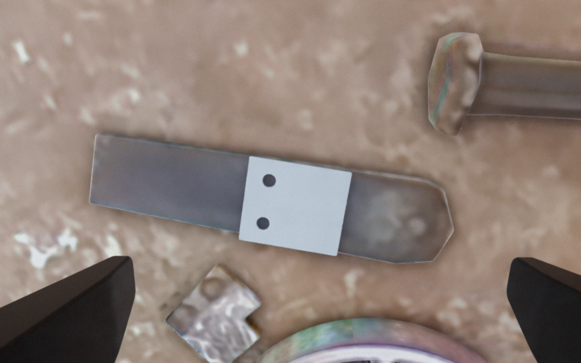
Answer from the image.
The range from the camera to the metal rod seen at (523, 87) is 17 cm.
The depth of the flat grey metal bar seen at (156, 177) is 21 cm.
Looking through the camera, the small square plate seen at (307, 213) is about 21 cm away.
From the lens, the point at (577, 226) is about 21 cm away.
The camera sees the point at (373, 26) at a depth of 19 cm.
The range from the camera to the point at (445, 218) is 20 cm.
